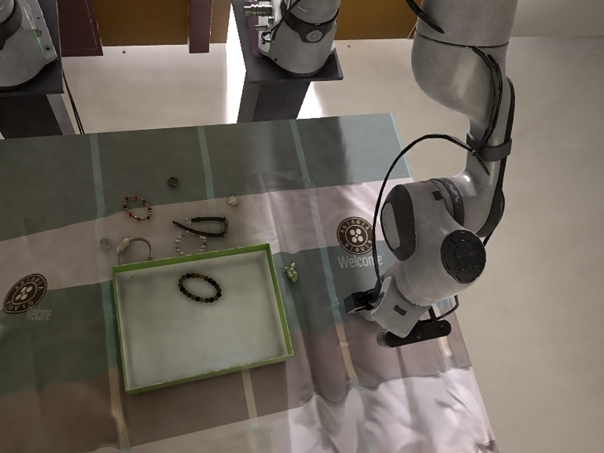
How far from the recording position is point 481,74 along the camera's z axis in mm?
576

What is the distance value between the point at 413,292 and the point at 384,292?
5.4 centimetres

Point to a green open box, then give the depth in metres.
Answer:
(153, 311), 0.890 metres

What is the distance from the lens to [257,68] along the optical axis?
1126 millimetres

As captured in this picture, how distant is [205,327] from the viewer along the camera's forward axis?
2.952ft

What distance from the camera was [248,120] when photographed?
140.6 cm

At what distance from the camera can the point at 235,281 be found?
3.091 ft

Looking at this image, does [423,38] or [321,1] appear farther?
[321,1]

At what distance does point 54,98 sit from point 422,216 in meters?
0.952

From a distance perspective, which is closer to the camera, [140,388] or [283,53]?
[140,388]

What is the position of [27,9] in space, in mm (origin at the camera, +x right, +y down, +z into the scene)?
(-532, -420, 962)

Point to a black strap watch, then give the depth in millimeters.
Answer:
[208, 219], 960 millimeters

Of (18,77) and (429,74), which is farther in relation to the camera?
(18,77)

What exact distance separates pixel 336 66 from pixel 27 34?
647 mm

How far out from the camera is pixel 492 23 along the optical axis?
542mm

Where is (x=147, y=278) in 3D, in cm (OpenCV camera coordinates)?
(-28.2, 9.5, 90.6)

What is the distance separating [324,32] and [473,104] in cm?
53.4

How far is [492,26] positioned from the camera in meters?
0.543

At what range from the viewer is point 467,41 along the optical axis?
55.1 cm

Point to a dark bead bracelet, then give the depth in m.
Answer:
(182, 290), 0.907 m
